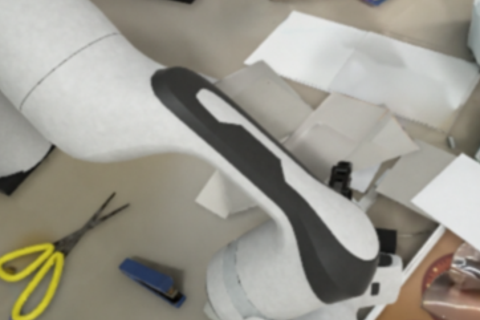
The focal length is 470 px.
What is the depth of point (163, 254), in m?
0.751
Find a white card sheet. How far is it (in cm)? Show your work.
Location: (348, 69)
Opposite edges: (270, 34), (466, 100)
Span in pixels = √((466 - 270)² + (100 - 34)²) = 207 px
Real span ≈ 44.1 cm
Distance from the camera = focal length × real span / span in pixels = 470 × 44.1 / 207 = 100.1 cm
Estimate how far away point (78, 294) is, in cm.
72.7
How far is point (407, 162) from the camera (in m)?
0.760
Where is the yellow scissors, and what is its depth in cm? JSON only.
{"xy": [59, 268], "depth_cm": 74.6}
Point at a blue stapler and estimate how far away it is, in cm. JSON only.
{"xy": [155, 282], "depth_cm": 66.7}
